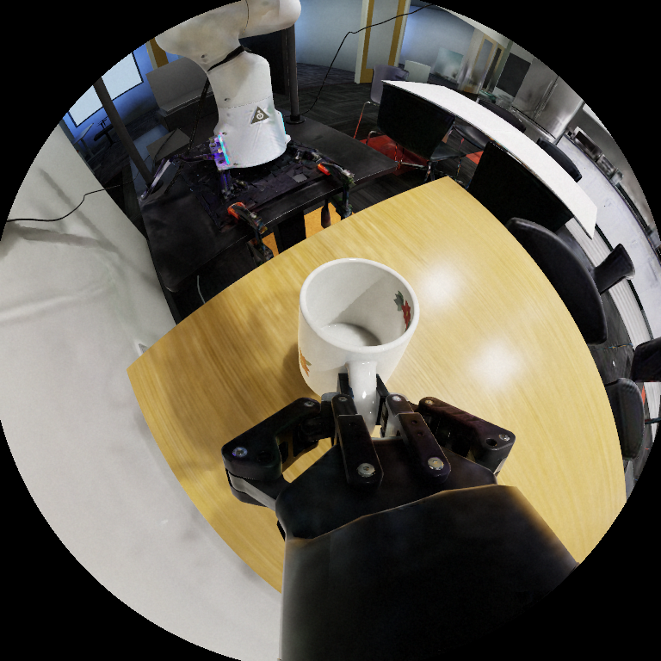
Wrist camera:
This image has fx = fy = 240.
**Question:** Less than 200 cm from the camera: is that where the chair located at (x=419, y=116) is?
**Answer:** Yes.

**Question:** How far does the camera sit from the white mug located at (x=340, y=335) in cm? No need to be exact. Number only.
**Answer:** 26

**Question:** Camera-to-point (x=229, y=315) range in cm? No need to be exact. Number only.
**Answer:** 30

